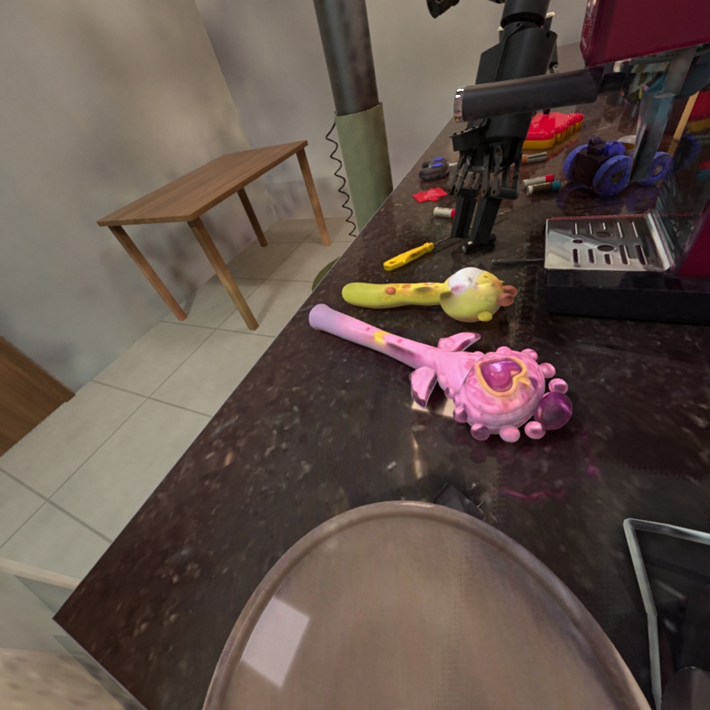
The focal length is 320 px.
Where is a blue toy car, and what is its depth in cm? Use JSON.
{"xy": [603, 176], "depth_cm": 47.4}
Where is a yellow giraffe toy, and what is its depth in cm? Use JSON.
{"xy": [467, 289], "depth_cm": 32.7}
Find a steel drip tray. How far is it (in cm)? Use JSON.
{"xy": [554, 258], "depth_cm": 35.2}
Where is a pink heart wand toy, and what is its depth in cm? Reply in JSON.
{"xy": [493, 390], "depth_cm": 25.2}
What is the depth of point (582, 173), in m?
0.51
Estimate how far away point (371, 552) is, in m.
0.09
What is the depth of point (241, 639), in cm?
8.4
